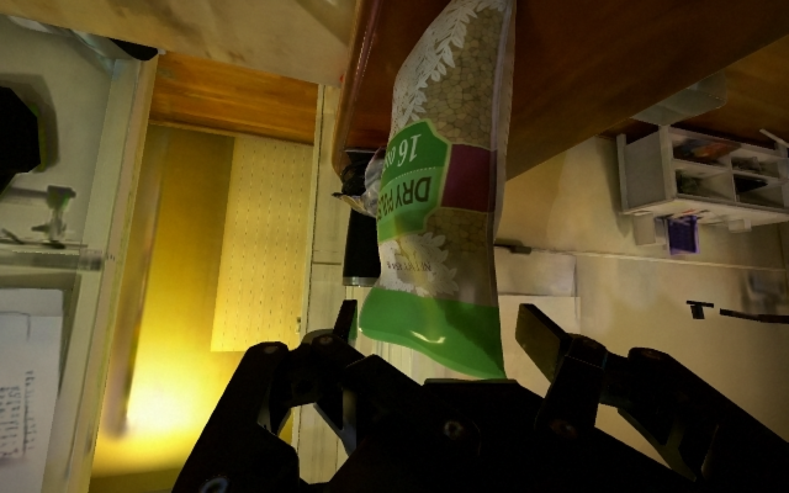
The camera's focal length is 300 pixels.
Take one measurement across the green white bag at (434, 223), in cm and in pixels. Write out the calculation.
Real size ≈ 19.3 cm
Edges: (431, 359), (441, 13)
Apparent size = √((441 - 431)² + (359 - 13)²) = 346 px
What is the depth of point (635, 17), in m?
0.188
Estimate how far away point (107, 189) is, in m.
1.335
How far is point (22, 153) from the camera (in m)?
1.192
